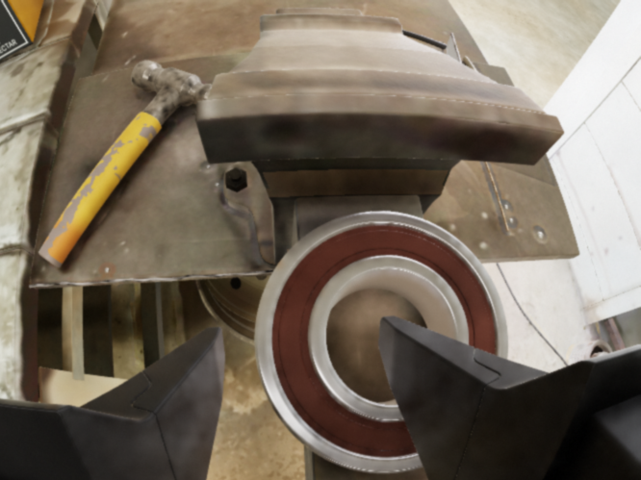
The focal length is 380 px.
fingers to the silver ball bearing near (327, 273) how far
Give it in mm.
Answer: I'd put it at 39 millimeters.
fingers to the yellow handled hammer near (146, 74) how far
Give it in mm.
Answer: I'd put it at 325 millimeters.
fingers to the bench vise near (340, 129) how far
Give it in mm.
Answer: I'd put it at 65 millimeters.
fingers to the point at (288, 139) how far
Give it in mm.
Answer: I'd put it at 62 millimeters.
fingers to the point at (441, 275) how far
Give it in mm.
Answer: I'd put it at 68 millimeters.
